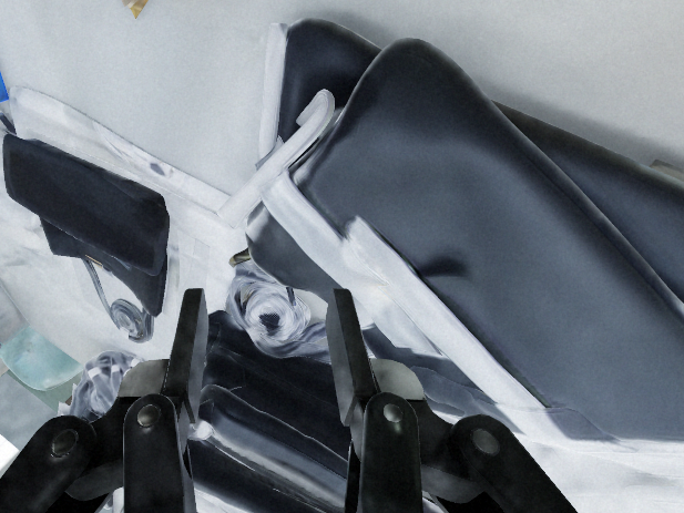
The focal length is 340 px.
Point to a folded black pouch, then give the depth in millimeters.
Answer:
[114, 229], 452 millimeters

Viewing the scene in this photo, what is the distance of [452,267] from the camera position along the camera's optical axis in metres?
0.29

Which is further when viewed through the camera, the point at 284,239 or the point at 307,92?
the point at 284,239

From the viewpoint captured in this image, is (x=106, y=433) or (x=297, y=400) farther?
(x=297, y=400)

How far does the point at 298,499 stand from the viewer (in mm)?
447

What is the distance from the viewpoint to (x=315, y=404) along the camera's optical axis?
51.2cm

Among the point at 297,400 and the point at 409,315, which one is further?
the point at 297,400

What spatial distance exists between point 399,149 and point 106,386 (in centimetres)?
109.2

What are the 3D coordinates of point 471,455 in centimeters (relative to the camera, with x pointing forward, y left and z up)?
(8.3, -2.5, -4.2)

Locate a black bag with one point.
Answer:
(512, 236)

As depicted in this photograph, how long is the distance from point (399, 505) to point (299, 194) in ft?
0.71

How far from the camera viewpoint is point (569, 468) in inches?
16.81

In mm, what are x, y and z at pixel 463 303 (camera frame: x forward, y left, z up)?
(312, -92, -37)

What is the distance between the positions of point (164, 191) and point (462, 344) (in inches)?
16.26

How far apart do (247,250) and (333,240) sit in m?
0.16

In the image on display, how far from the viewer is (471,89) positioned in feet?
0.74

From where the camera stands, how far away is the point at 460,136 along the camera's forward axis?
9.19 inches

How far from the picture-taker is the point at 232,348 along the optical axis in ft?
1.78

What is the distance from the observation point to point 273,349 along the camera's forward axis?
51.4cm
